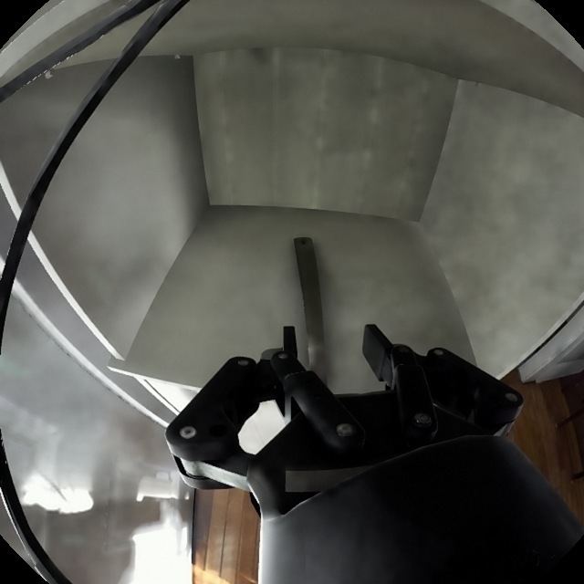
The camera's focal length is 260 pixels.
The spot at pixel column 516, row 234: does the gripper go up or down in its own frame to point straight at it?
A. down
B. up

B

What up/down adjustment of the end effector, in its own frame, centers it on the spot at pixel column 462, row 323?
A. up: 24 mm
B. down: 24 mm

B

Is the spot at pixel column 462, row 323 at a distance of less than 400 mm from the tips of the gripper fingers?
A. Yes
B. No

A

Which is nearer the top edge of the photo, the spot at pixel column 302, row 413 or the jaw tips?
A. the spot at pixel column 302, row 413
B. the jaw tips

B

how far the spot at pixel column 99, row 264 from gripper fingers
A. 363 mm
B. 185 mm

B

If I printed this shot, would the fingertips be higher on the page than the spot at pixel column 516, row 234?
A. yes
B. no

B

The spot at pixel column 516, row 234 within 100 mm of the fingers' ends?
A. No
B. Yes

A

